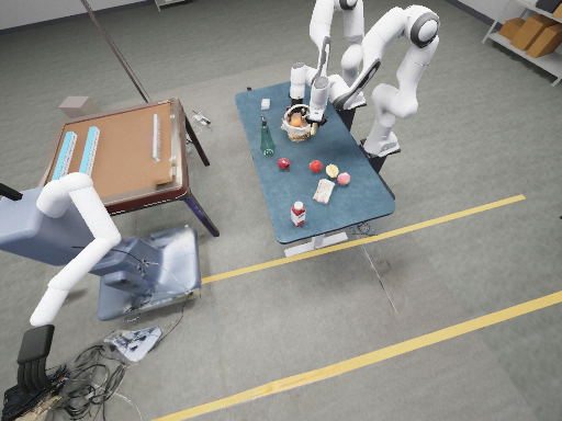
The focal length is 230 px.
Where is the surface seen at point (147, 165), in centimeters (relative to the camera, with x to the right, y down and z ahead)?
(-91.5, -31.3, 155.0)

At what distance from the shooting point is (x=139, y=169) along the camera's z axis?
5.033 ft

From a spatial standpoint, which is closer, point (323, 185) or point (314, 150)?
point (323, 185)

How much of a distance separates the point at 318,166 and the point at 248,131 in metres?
0.630

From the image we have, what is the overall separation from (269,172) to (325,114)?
67.3 cm

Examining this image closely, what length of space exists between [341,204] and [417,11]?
888 millimetres

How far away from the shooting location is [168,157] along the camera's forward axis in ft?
5.163

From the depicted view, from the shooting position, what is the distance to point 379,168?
160.8cm

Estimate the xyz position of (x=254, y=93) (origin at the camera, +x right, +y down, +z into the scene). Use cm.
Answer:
(-22.3, -97.0, 187.5)

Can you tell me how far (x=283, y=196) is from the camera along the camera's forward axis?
136.1 centimetres

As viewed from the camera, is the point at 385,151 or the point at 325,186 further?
the point at 385,151

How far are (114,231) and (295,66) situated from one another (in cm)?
126.2

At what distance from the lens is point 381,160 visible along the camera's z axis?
5.030ft

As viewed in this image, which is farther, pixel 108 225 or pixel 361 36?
pixel 361 36

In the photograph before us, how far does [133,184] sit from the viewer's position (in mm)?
1472

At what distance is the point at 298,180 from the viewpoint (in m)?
1.415

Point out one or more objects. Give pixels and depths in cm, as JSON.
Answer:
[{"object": "green spray bottle", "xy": [268, 150], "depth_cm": 145.8}, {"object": "cloth lined basket", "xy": [303, 132], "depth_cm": 146.9}, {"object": "white paper food package", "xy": [328, 185], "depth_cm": 133.8}]

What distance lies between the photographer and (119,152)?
1.623 m
